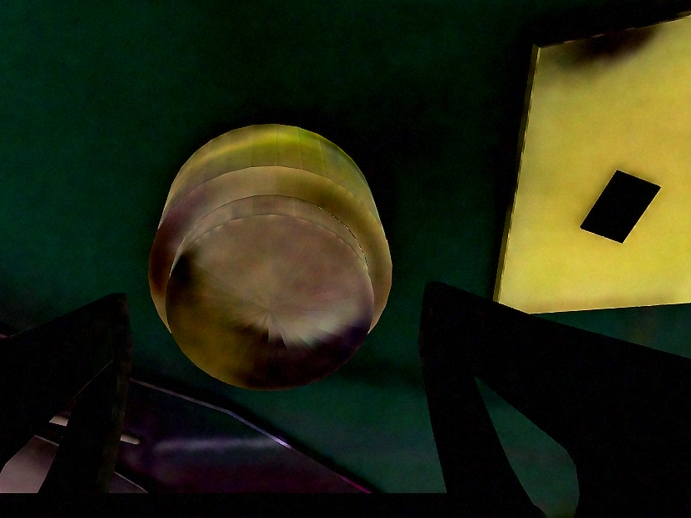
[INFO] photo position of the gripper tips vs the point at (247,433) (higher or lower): Higher
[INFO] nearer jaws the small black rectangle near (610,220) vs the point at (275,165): The point at (275,165)
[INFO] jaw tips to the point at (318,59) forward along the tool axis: 3.9 cm
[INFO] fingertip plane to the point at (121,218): 3.9 cm
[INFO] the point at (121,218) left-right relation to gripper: Left
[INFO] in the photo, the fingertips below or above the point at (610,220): Below
